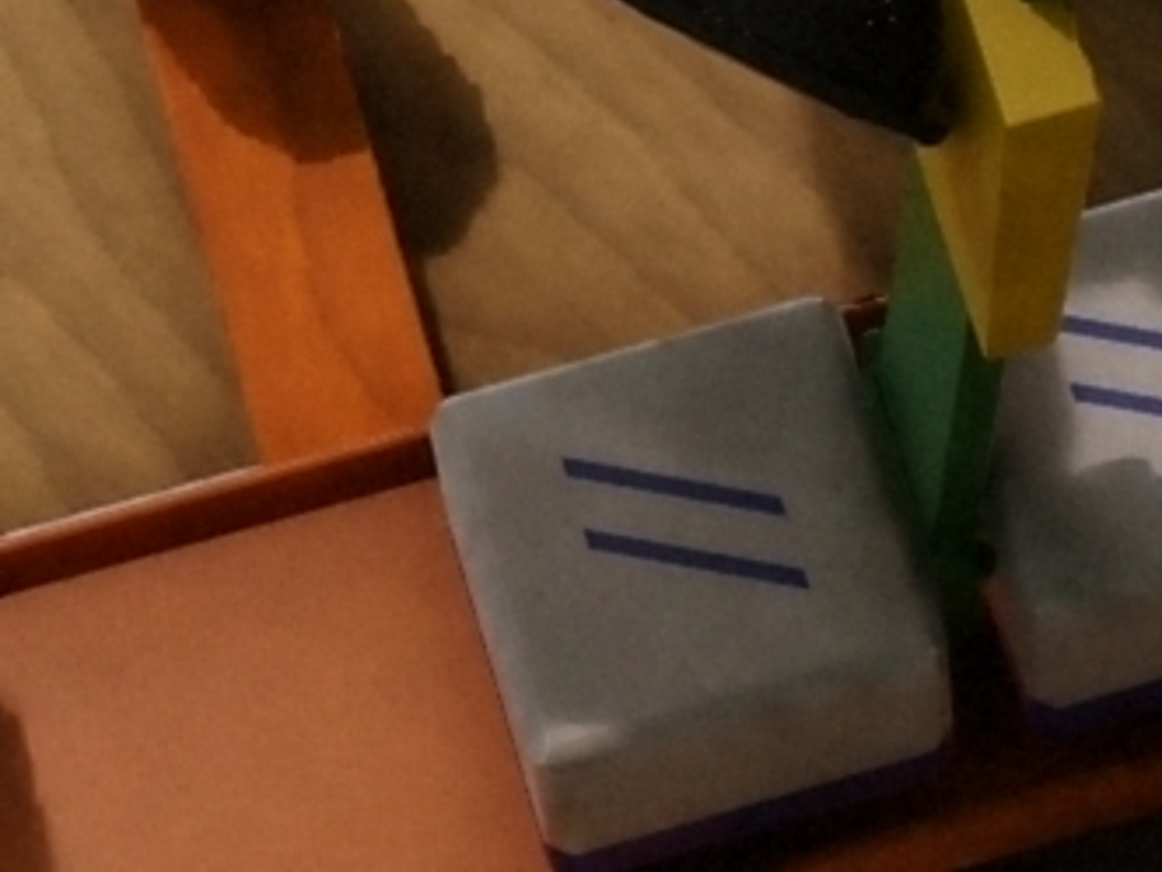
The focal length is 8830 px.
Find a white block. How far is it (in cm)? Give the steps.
Location: (785, 600)
Endpoints: (627, 346), (767, 825)
Apparent size = √((767 − 627)² + (825 − 346)²) = 499 px
Physical size ≈ 3.1 cm
Distance from the camera = focal length × physical size / apparent size = 8830 × 3.1 / 499 = 54.9 cm
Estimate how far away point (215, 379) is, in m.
0.569
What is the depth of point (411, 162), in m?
0.576
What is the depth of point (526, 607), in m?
0.530
